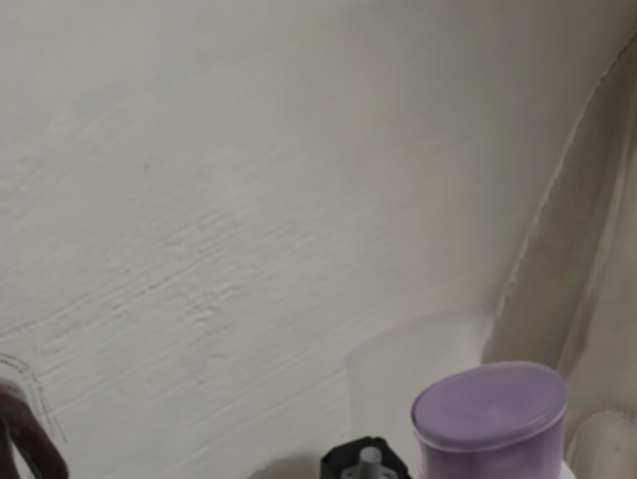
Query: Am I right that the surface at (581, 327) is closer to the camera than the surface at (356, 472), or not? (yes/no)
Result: No.
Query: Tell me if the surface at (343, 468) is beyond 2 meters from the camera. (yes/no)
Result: No.
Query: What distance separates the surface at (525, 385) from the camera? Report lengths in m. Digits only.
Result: 1.170
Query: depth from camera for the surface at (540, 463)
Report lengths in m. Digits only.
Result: 1.168
